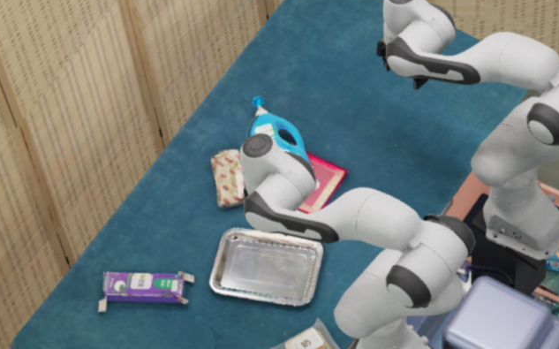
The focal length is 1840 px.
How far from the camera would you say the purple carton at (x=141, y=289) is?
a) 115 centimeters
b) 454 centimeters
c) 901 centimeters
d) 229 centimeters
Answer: b
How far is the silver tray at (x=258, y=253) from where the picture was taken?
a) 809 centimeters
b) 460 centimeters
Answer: b
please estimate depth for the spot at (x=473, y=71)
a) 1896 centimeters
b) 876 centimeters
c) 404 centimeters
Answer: c
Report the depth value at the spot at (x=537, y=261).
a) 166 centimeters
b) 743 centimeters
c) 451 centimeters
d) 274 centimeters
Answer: c
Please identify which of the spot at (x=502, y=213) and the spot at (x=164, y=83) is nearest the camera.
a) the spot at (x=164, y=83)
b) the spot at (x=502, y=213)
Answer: b
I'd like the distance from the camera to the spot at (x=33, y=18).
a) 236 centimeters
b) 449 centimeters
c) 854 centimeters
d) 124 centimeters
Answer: b
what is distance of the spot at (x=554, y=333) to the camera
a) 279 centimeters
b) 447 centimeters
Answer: b
